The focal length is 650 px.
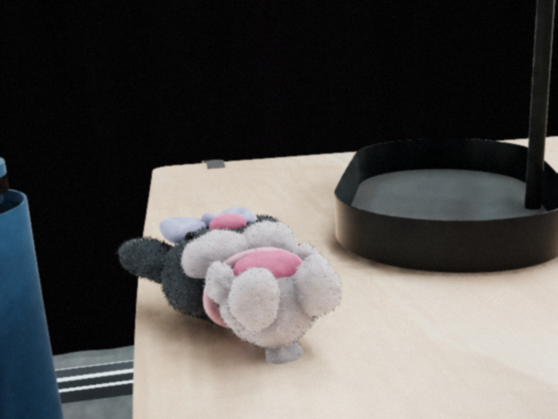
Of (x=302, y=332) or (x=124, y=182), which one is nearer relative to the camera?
(x=302, y=332)

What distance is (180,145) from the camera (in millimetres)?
1574

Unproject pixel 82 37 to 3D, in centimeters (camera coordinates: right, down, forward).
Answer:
(-43.8, -38.2, 145.9)

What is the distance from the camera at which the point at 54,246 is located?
62.06 inches

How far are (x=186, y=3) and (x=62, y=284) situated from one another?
736 mm

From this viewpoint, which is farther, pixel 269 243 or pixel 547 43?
pixel 547 43

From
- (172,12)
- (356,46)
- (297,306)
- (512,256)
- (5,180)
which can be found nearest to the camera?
(297,306)

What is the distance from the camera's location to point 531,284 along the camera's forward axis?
0.367 metres

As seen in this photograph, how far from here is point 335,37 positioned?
1.620m

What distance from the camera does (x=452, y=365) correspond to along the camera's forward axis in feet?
0.929

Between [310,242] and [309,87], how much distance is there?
1.238 m

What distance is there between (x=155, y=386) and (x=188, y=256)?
6.2 cm

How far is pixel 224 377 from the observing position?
282 mm

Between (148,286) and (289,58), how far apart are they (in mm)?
1311

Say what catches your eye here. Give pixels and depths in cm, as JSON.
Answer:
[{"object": "black oval tray", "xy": [404, 222], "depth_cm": 38.7}]

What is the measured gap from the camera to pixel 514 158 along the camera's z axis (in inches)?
23.98

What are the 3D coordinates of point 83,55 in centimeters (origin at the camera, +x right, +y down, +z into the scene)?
(-43.9, -34.5, 146.8)

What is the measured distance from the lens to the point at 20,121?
58.28 inches
